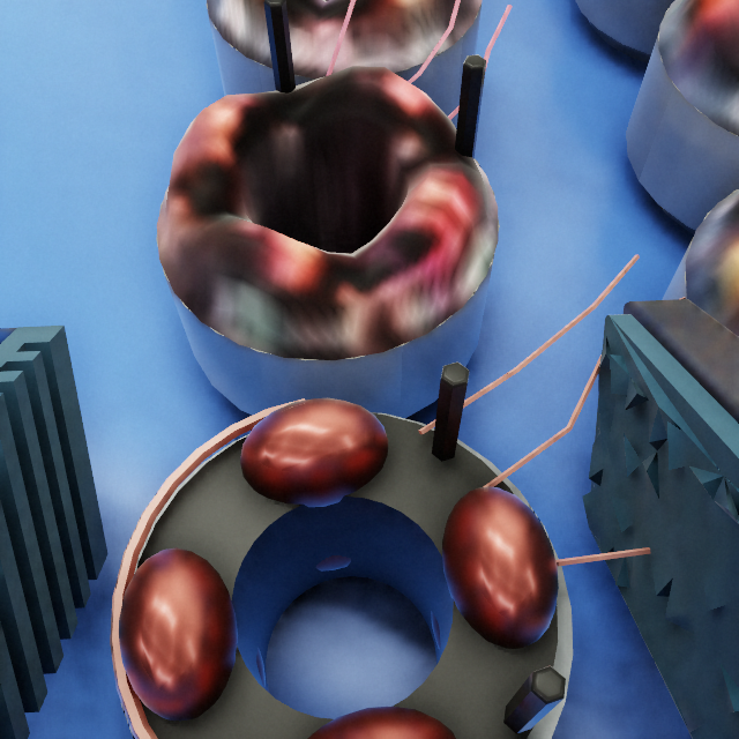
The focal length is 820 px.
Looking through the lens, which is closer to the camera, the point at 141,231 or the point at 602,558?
the point at 602,558

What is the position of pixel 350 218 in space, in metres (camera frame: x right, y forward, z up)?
(-0.002, 0.097, 0.018)

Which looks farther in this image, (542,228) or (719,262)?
(542,228)

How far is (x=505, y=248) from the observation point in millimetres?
108

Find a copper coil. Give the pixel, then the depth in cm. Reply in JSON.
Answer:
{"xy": [366, 214], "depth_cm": 9.5}

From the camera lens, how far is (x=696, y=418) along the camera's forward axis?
54 mm

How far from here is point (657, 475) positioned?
2.40 inches

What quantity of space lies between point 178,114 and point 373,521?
0.257 feet

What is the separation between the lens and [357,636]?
8.2 cm

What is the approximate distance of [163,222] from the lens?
8.4 centimetres

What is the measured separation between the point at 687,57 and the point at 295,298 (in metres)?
0.057

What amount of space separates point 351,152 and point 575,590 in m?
0.052

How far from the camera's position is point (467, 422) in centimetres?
9.5

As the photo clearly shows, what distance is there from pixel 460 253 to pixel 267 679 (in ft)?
0.149

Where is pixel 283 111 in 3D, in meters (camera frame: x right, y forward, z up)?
(-0.009, 0.086, 0.027)

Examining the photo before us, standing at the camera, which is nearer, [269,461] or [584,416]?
[269,461]

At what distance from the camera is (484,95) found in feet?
0.405

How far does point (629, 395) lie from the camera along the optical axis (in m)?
0.064
